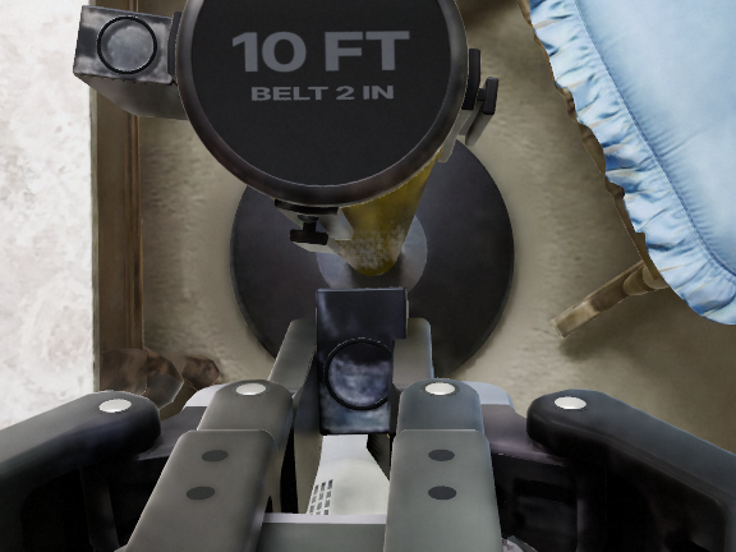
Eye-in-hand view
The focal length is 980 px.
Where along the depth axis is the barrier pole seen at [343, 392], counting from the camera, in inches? Roughly 6.8 inches.
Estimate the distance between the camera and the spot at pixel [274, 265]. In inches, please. Maybe 46.8 inches.
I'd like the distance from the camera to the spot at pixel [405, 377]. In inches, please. Roughly 6.1 inches from the viewpoint.
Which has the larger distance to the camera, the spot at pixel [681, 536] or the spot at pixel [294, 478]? The spot at pixel [294, 478] is farther.
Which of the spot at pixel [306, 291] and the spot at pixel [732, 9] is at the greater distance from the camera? the spot at pixel [306, 291]
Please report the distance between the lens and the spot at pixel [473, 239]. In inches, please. 46.7 inches.
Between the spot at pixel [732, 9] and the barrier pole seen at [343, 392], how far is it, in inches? Close to 28.6 inches.
